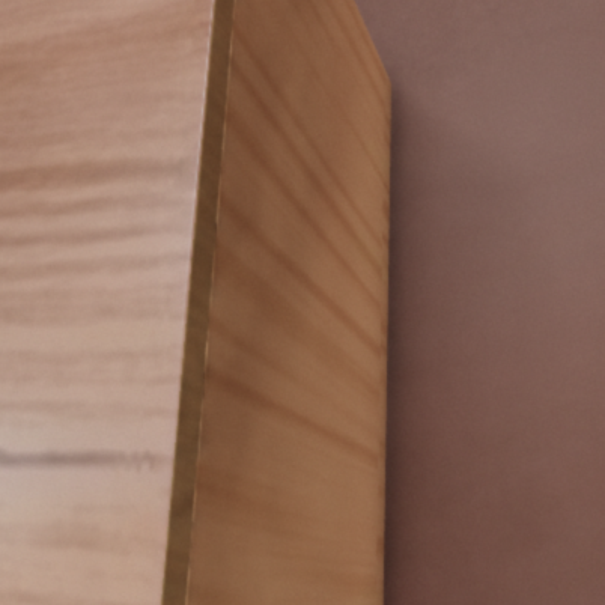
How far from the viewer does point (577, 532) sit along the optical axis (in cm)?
36.8

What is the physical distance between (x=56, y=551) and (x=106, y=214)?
0.080 m

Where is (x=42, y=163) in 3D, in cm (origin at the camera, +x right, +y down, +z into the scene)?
(-6.9, -3.7, 23.3)

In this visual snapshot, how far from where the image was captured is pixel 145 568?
0.194 m

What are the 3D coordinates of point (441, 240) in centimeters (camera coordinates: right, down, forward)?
(6.1, -2.8, 41.6)

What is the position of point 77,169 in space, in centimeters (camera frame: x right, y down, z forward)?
(-5.8, -3.4, 22.9)

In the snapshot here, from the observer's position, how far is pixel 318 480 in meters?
0.301

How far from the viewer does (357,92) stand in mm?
377

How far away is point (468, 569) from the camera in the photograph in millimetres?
375

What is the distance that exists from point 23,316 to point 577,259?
0.254m

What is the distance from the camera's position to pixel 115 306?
21.4 cm

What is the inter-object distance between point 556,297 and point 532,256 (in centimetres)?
2.0

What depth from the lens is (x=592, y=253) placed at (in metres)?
0.395

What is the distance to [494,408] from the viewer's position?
389 millimetres

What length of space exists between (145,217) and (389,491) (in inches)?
8.40

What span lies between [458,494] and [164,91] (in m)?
0.226

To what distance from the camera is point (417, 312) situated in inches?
16.14
